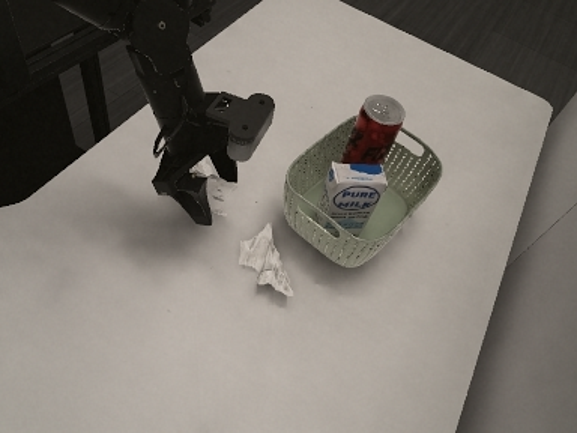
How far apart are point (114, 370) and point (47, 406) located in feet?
0.224

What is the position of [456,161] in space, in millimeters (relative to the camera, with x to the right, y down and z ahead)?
(278, -91, 820)

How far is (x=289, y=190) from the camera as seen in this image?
59.8cm

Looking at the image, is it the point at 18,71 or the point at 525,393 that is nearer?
the point at 525,393

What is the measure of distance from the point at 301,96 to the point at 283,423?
0.529 metres

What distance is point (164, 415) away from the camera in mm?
505

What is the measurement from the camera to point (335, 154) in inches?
28.58

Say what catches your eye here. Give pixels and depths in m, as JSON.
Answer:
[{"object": "red drink can", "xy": [374, 125], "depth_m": 0.615}, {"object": "white crumpled tissue", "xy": [260, 254], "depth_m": 0.626}]

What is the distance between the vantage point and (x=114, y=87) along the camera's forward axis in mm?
1838

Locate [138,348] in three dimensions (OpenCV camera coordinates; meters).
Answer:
(-0.162, 0.142, 0.540)

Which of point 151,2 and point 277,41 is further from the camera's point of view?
point 277,41

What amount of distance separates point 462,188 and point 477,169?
6.1cm

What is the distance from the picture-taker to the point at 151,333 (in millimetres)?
553

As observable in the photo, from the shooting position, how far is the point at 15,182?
1.121 meters

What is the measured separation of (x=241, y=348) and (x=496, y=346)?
13.02 inches

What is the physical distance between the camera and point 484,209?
766 millimetres

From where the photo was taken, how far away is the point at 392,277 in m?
0.658

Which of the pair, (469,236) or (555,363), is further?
(469,236)
